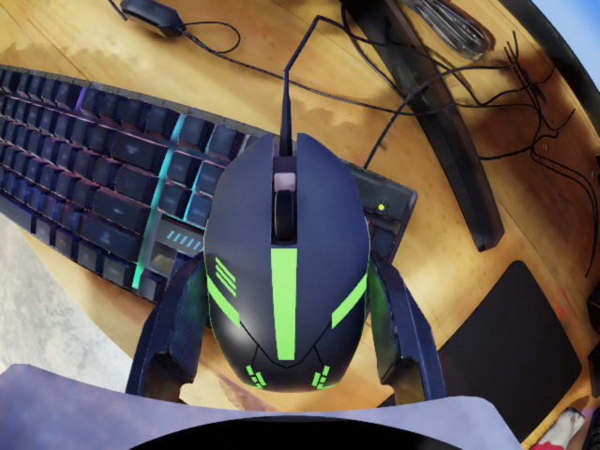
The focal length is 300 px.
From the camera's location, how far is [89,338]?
969mm

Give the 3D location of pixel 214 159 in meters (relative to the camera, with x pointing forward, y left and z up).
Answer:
(0.168, 0.050, 0.038)

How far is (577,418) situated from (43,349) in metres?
1.767

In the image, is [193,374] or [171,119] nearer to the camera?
[193,374]

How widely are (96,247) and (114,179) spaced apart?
0.047 metres

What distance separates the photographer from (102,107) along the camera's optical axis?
14.9 centimetres

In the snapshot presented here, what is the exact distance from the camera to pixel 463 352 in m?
0.200

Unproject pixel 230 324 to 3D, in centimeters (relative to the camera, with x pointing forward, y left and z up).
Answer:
(10.4, 2.5, -3.6)

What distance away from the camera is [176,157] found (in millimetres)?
155

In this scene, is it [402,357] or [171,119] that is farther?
[171,119]

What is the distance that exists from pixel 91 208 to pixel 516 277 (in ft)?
1.040

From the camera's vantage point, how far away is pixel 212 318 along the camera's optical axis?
0.357ft

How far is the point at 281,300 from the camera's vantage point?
0.329 feet

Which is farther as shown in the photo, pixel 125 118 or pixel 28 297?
pixel 28 297

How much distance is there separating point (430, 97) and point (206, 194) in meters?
0.156

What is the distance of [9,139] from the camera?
0.501 ft

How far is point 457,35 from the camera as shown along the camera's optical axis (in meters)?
0.165
